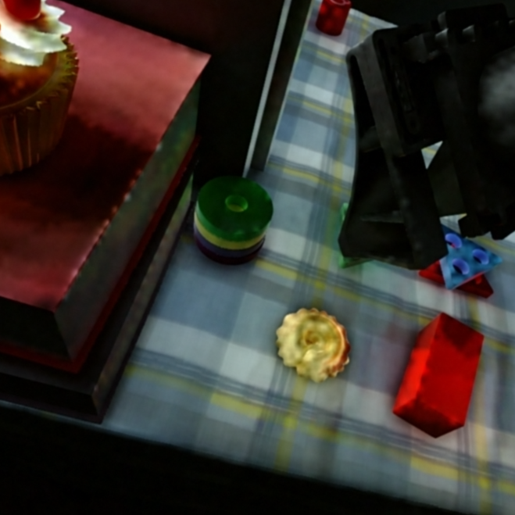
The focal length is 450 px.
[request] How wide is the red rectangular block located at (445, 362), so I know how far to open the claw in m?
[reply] 0.038
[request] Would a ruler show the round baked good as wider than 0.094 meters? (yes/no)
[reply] no
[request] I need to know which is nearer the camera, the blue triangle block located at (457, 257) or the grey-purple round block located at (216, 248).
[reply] grey-purple round block
